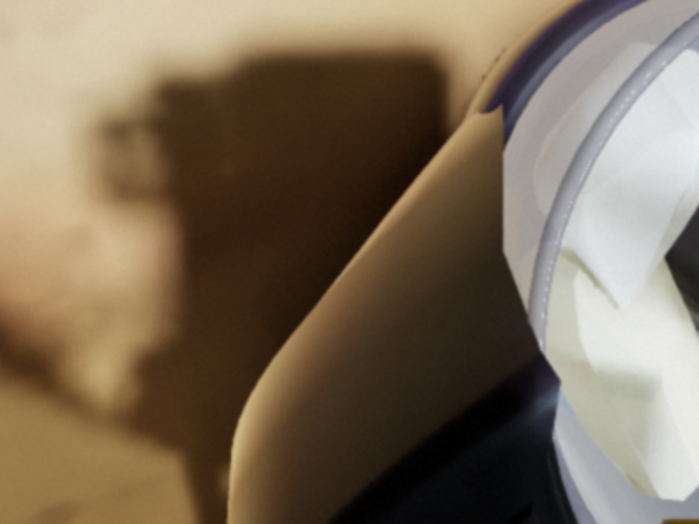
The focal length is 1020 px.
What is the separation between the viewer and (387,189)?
0.222 m

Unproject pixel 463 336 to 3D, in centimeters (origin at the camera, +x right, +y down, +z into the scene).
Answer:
(1.6, 1.0, 13.9)

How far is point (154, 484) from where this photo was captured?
0.237 meters

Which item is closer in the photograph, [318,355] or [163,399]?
[318,355]

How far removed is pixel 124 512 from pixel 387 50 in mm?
120

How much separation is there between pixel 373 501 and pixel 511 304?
3.3cm

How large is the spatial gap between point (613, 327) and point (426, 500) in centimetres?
5.2

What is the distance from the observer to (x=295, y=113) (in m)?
0.219

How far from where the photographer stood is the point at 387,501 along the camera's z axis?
12.3 centimetres

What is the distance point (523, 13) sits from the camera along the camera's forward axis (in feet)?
0.702

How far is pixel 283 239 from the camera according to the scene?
0.225m

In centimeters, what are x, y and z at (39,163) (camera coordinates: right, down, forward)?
(-6.5, -2.1, 22.1)

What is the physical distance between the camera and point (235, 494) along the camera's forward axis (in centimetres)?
16.2

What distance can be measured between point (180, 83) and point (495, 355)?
114mm

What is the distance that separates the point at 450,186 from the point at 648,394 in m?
0.049

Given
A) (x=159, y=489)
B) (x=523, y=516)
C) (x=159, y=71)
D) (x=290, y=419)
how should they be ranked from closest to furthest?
(x=523, y=516) → (x=290, y=419) → (x=159, y=71) → (x=159, y=489)

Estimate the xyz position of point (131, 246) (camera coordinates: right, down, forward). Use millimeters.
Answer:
(-47, -3, 225)

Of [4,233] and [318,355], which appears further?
[4,233]

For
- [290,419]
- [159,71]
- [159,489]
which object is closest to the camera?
[290,419]

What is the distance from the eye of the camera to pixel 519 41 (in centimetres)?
20.3

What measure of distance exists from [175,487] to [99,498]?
0.017 m

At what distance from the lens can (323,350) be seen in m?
0.168
